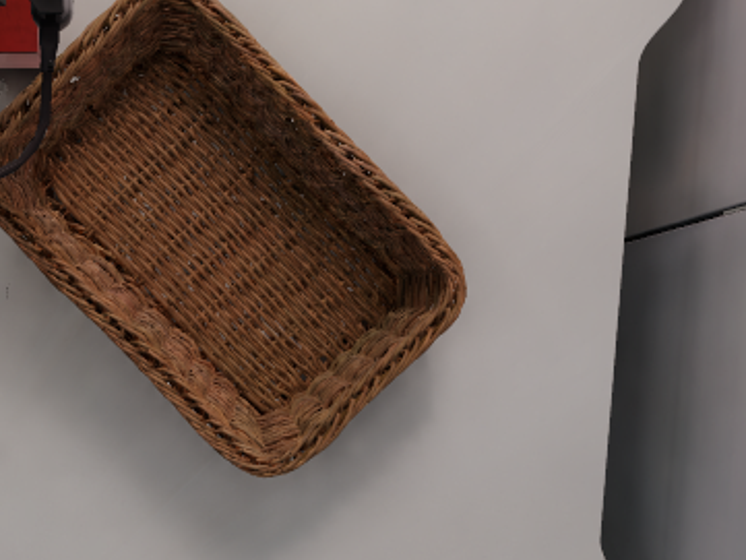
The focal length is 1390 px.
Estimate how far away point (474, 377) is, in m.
0.968
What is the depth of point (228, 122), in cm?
94.5
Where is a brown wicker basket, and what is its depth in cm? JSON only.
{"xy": [87, 275], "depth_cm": 91.2}
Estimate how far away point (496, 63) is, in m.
0.957
